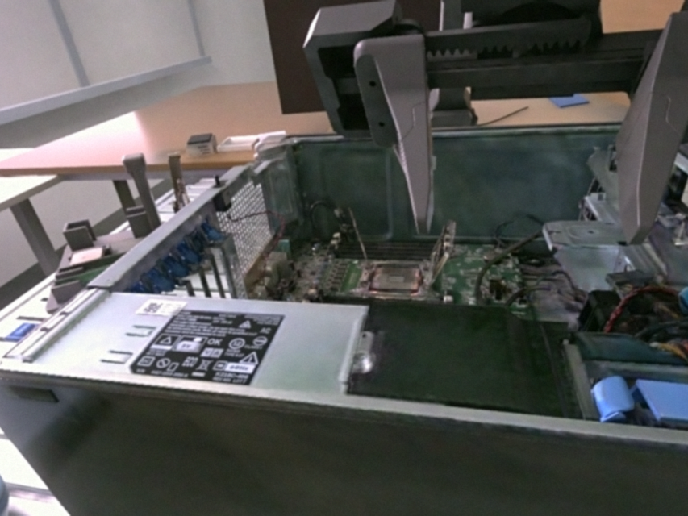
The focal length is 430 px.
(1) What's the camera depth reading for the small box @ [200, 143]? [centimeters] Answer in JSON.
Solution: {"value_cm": 139.3}
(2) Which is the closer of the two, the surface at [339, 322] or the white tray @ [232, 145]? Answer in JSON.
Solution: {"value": "surface at [339, 322]"}
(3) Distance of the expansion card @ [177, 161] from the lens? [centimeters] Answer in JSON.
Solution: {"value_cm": 69.4}
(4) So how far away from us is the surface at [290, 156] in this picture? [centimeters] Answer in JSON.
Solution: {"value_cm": 53.8}
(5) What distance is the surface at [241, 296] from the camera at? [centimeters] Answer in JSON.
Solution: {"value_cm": 43.1}
